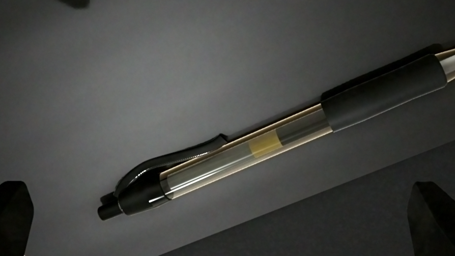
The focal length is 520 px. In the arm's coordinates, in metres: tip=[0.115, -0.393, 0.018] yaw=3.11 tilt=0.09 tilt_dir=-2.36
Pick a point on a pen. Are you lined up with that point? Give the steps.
Pen: at (412, 80)
Where the gripper would land: (216, 83)
Error right in the picture ≈ 0.060 m
Error up in the picture ≈ 0.003 m
Picture right, in the arm's axes = (cos(yaw), sin(yaw)) = (cos(3.11), sin(3.11)) = (-1.000, 0.032)
Picture up, in the arm's axes = (-sin(yaw), cos(yaw)) = (-0.032, -1.000)
Move = error right × picture right + error up × picture up = 0.060 × (-1.000, 0.032) + 0.003 × (-0.032, -1.000) = (-0.060, -0.001) m
Target = tip + move = (0.115, -0.393) + (-0.060, -0.001) = (0.055, -0.394) m
Length of the move = √((-0.060)² + (-0.001)²) = 0.060 m
Lined up (within 0.02 m)? 0.060 ≥ 0.02, so no
